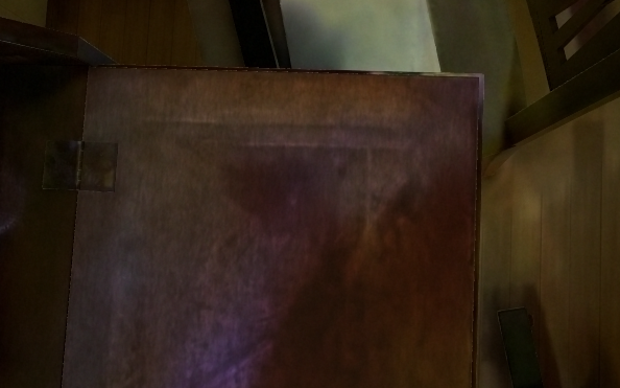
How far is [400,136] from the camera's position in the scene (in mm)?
508

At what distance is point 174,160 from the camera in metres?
0.521

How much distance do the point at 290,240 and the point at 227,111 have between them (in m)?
0.120

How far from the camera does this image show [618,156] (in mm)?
1248

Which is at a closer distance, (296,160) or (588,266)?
(296,160)

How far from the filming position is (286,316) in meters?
0.502

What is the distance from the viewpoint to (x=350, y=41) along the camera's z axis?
86.7cm

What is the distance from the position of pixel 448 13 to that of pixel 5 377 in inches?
27.04

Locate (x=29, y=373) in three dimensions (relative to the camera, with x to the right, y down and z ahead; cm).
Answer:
(-23.2, 14.9, 51.6)

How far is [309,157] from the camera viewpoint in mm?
513

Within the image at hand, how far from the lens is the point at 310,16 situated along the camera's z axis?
0.877 meters

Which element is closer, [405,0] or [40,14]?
[405,0]

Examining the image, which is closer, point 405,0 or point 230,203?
point 230,203

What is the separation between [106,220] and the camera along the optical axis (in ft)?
1.710

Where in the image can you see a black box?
[263,48]

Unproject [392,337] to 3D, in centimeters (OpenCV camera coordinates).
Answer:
(6.6, 11.3, 49.5)

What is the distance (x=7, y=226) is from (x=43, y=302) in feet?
0.239

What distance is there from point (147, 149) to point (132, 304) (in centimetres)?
13.0
